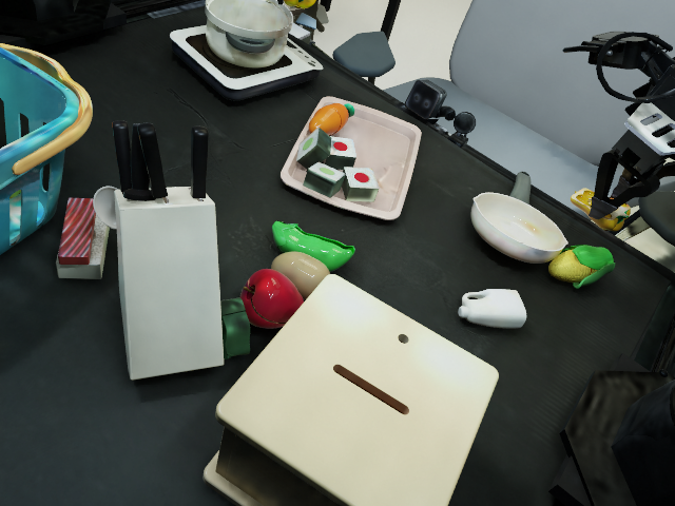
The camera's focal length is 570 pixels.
Can you tell if the white toy stove at (303,63) is closer to the camera than the red toy fruit at (271,290)?
[A] Yes [B] No
B
The surface at (586,249) is it farther from camera than the teal basket at (43,98)?
[A] Yes [B] No
A
For this image, is the camera closer to the wooden box at (380,383) or not, when compared with the small white container at (492,311)?
[A] Yes [B] No
A
